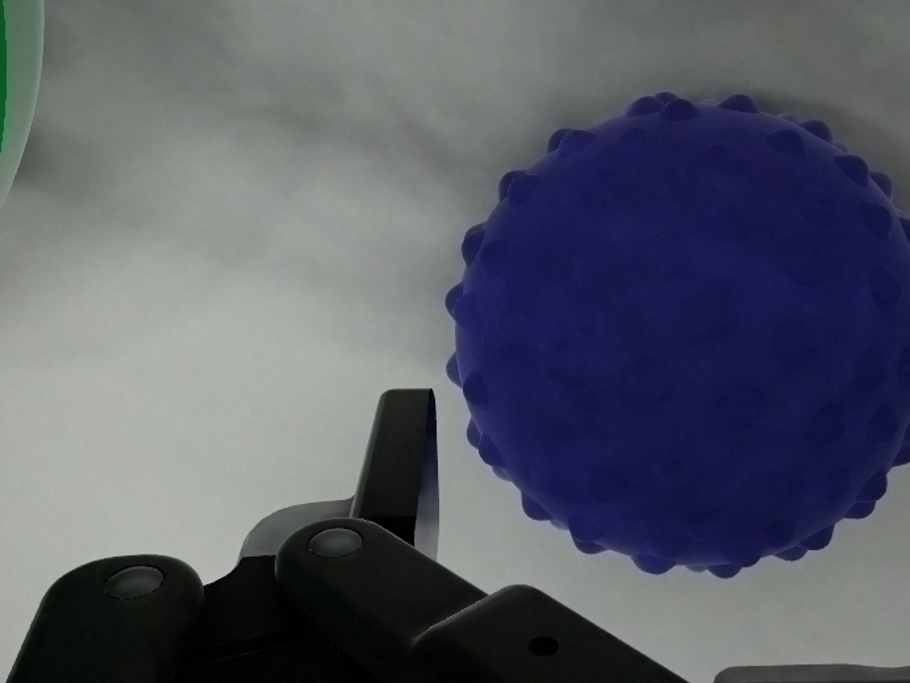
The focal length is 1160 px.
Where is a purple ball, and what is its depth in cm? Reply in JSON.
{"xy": [693, 246], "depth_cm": 16.9}
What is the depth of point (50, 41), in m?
0.228
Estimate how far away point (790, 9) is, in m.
0.228
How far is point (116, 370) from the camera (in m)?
0.252
